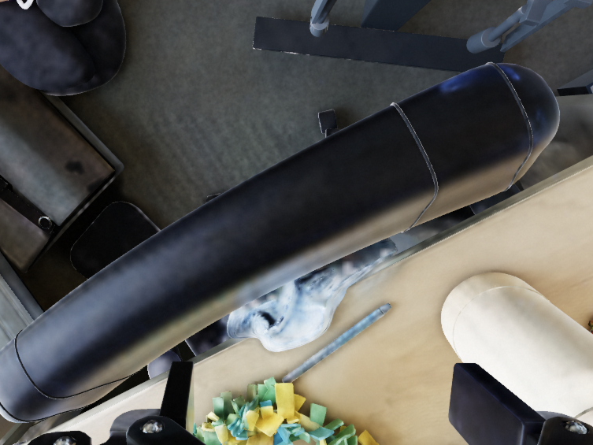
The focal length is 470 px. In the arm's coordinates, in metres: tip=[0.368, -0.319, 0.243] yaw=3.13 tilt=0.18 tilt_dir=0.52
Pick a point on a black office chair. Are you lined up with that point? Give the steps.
Black office chair: at (479, 149)
Where the gripper would land: (308, 245)
Offset right in the image ≈ 0.103 m
Offset up in the image ≈ 0.070 m
Image right, in the arm's axes = (cos(yaw), sin(yaw)) = (cos(3.13), sin(3.13)) = (-1.000, 0.012)
Image up, in the arm's axes = (-sin(yaw), cos(yaw)) = (-0.012, -1.000)
Move = offset right × image right + offset up × image up = 0.103 × (-1.000, 0.012) + 0.070 × (-0.012, -1.000) = (-0.104, -0.069) m
Target = tip + move = (0.368, -0.319) + (-0.104, -0.069) = (0.264, -0.388) m
Length of the move = √((-0.104)² + (-0.069)²) = 0.125 m
Lined up (within 0.02 m)? 0.125 ≥ 0.02, so no
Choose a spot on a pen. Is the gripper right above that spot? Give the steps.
Pen: at (337, 343)
Where the gripper would land: (308, 245)
Offset right in the image ≈ 0.042 m
Offset up in the image ≈ -0.144 m
Image right, in the arm's axes = (cos(yaw), sin(yaw)) = (cos(3.13), sin(3.13)) = (-1.000, 0.012)
Image up, in the arm's axes = (-sin(yaw), cos(yaw)) = (-0.012, -1.000)
Move = offset right × image right + offset up × image up = 0.042 × (-1.000, 0.012) + (-0.144) × (-0.012, -1.000) = (-0.040, 0.145) m
Target = tip + move = (0.368, -0.319) + (-0.040, 0.145) = (0.328, -0.174) m
Length of the move = √((-0.040)² + 0.145²) = 0.150 m
Lined up (within 0.02 m)? 0.150 ≥ 0.02, so no
